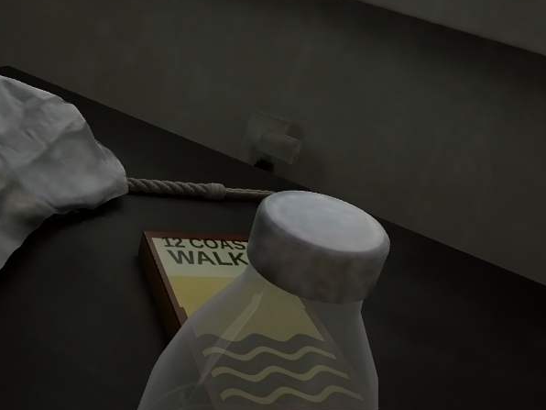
Determine whether the twisted rope @ (216, 193) is positioned at a distance of less than 10 inches from the camera.
A: Yes
B: No
B
Compared with the spot at pixel (62, 335), is the spot at pixel (543, 127) farther from the camera?
A: Yes
B: No
A
What's the camera's distance to the spot at pixel (18, 404)?
A: 5.9 inches
B: 8.8 inches
C: 13.0 inches
C
From this vantage point, how far off is the spot at pixel (28, 339)?
A: 26.5 inches
B: 14.7 inches
C: 8.2 inches
B
Which object has the greater depth, the spot at pixel (139, 359) or the spot at pixel (71, 209)?
A: the spot at pixel (71, 209)
B: the spot at pixel (139, 359)
A
How far does the spot at pixel (402, 8) lie from the point of view of this shot?
A: 10.9 inches
B: 16.2 inches
C: 35.9 inches
D: 24.1 inches
C
